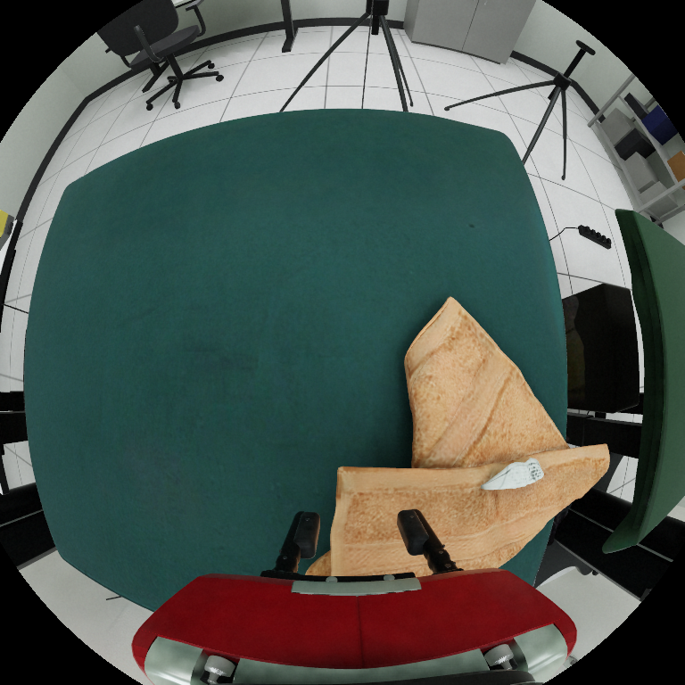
In the camera picture, the jaws need to travel toward pixel (262, 184) by going up.
Along the tool axis, pixel (262, 184) sits beyond the tool tip by 8.7 centimetres.
The along-axis distance from the fingertips to pixel (131, 566) works out to 8.5 centimetres.
Pixel (427, 486) is located 6.9 centimetres from the end effector's fingertips.
The horizontal offset in the image from the tool tip to pixel (262, 184) is 8.7 centimetres left.
The left/right displacement of pixel (131, 566) relative to the tool tip is 27.9 centimetres left.
